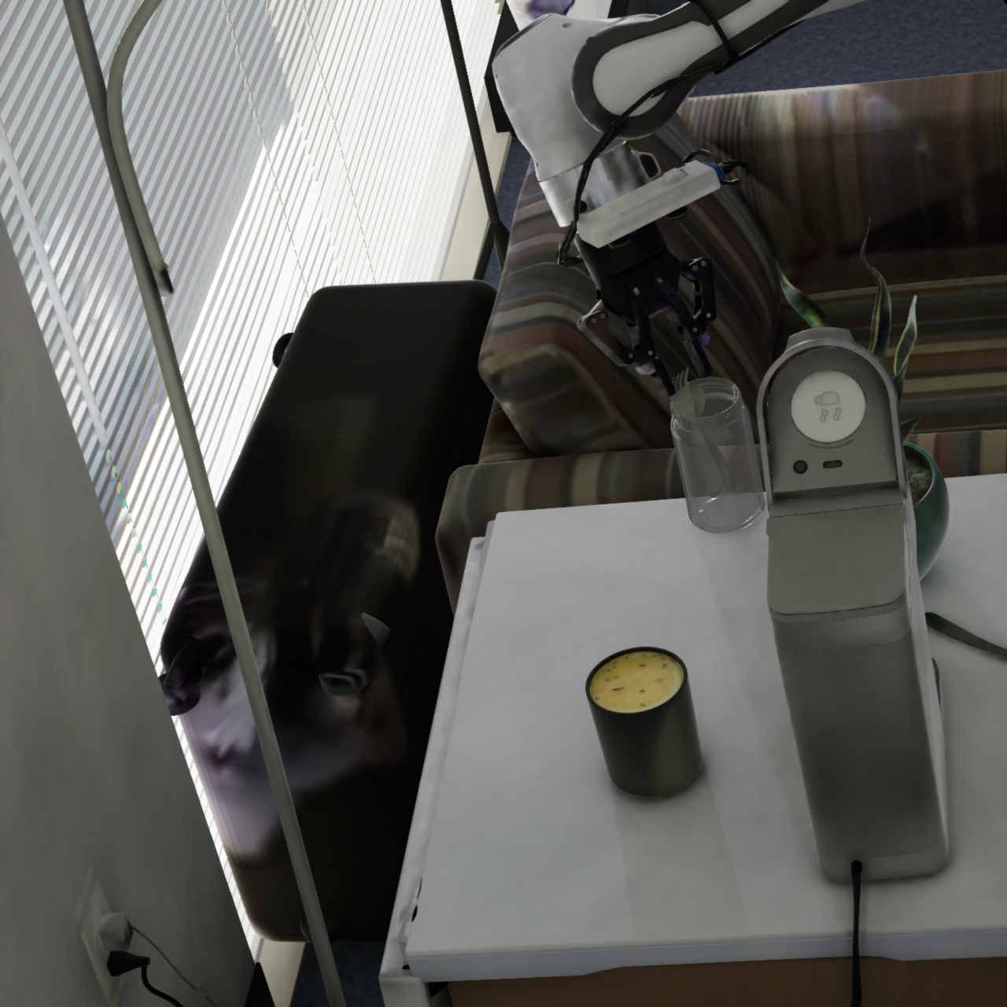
For a 0.1 metres opening, is the dark cylindrical container at (636, 688) narrow enough?
Answer:
Yes
how far is the gray coffee maker at (851, 672) from the clear glass jar at (726, 461) in real life
(in meters) Roughly is fine.
Answer:
0.5 metres
dist the black power cord at (856, 985) to the dark cylindrical container at (636, 688)? (in meters) Roughly is fine.
Answer:
0.3 metres
Estimate how far from the lens the dark cylindrical container at (636, 688) is. (in meters) Roughly is fine.
Answer:
2.8 metres
